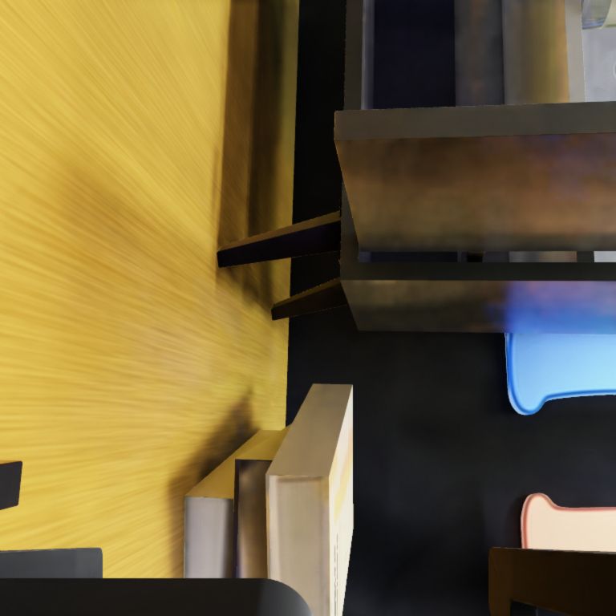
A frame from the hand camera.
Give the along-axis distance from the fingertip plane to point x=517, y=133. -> 5.5 inches ahead.
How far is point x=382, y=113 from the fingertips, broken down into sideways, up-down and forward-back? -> Go 1.5 inches to the right, 6.1 inches up and 5.9 inches forward.
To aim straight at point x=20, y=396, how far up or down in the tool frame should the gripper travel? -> Move 0.9 inches up.
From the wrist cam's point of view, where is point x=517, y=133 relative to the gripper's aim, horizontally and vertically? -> Approximately 3.9 inches to the right and 5.6 inches up.
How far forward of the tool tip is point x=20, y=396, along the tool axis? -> That'd be 4.9 inches.
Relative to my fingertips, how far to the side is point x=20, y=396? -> 4.9 inches to the left or so.
